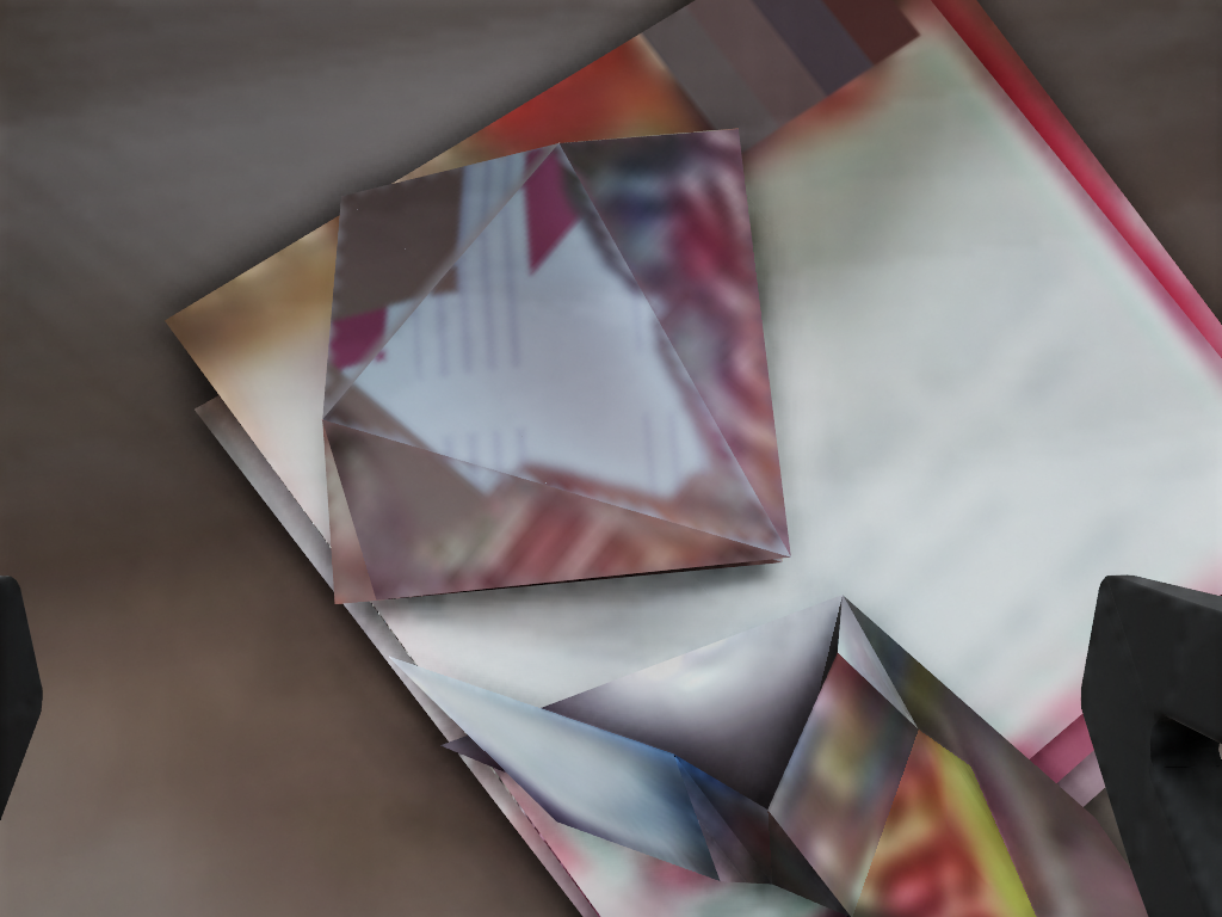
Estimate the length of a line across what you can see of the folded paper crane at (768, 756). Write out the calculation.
Physical span ≈ 4.1 cm
Edge pixels: (768, 622), (768, 883)
Apparent span = 883 − 622 = 261 px
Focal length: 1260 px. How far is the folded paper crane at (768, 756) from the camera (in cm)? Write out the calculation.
Distance from the camera = focal length × physical span ÷ apparent span = 1260 × 4.1 ÷ 261 = 19.8 cm
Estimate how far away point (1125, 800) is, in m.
0.109
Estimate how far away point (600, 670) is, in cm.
20.6
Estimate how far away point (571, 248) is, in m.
0.205
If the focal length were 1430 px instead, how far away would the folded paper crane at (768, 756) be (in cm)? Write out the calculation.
Distance from the camera = focal length × physical span ÷ apparent span = 1430 × 4.1 ÷ 261 = 22.5 cm
